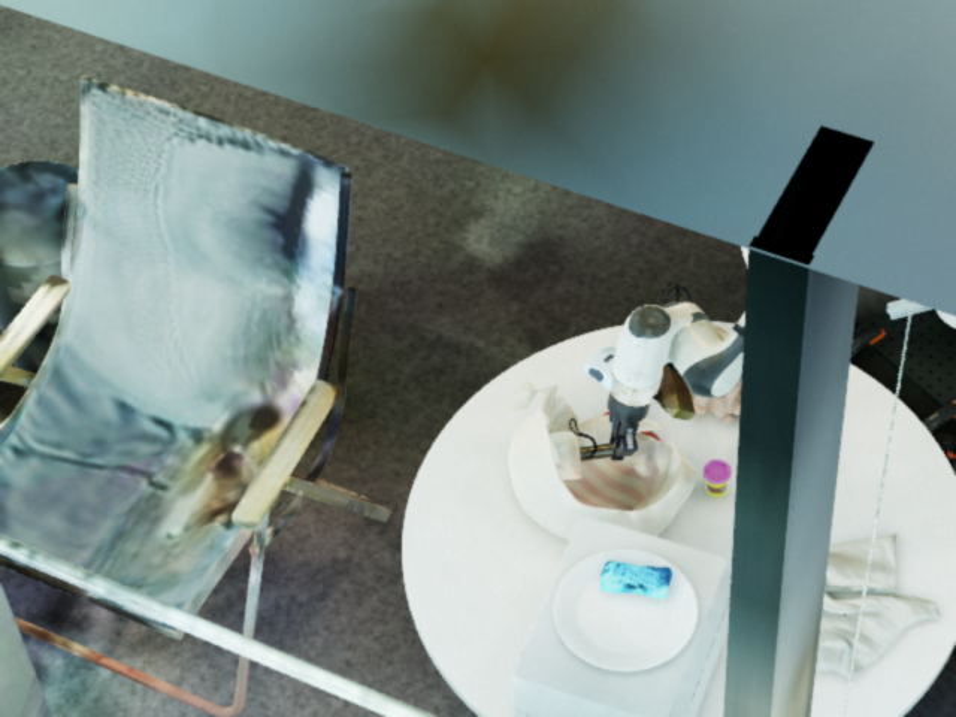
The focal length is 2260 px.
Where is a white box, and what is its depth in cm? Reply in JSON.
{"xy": [571, 690], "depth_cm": 361.1}
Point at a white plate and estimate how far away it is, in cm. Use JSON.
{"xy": [622, 628], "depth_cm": 367.8}
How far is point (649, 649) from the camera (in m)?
3.650
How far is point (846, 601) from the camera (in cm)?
384.8
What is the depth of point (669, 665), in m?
3.631
